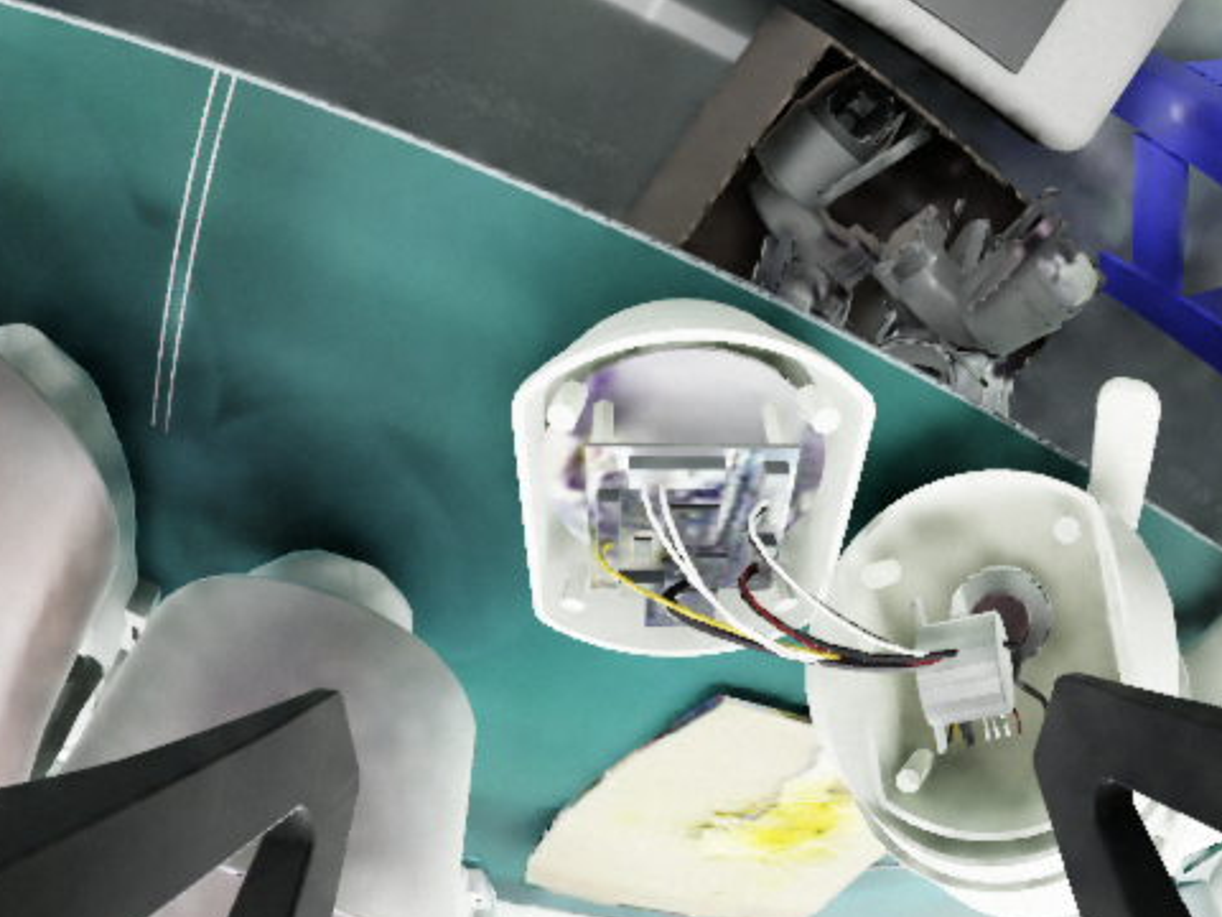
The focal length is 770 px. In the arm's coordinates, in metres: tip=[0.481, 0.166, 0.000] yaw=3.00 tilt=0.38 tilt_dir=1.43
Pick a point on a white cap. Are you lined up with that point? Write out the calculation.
White cap: at (675, 419)
Where the gripper would land: (680, 357)
Error right in the image ≈ 0.000 m
Error up in the image ≈ -0.015 m
Image right, in the arm's axes = (cos(yaw), sin(yaw)) = (cos(3.00), sin(3.00)) = (-0.990, 0.141)
Image up, in the arm's axes = (-sin(yaw), cos(yaw)) = (-0.141, -0.990)
Move = error right × image right + error up × image up = 0.000 × (-0.990, 0.141) + (-0.015) × (-0.141, -0.990) = (0.002, 0.015) m
Goal = tip + move = (0.481, 0.166) + (0.002, 0.015) = (0.483, 0.181) m
Distance to move = √(0.002² + 0.015²) = 0.015 m
Lined up (within 0.02 m)? 0.015 < 0.02, so yes
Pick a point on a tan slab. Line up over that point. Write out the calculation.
Tan slab: at (724, 770)
Where the gripper would land: (680, 357)
Error right in the image ≈ 0.028 m
Error up in the image ≈ -0.200 m
Image right, in the arm's axes = (cos(yaw), sin(yaw)) = (cos(3.00), sin(3.00)) = (-0.990, 0.141)
Image up, in the arm's axes = (-sin(yaw), cos(yaw)) = (-0.141, -0.990)
Move = error right × image right + error up × image up = 0.028 × (-0.990, 0.141) + (-0.200) × (-0.141, -0.990) = (0.000, 0.202) m
Goal = tip + move = (0.481, 0.166) + (0.000, 0.202) = (0.481, 0.368) m
Distance to move = √(0.000² + 0.202²) = 0.202 m
Lined up before the move (within 0.02 m)? 0.202 ≥ 0.02, so no
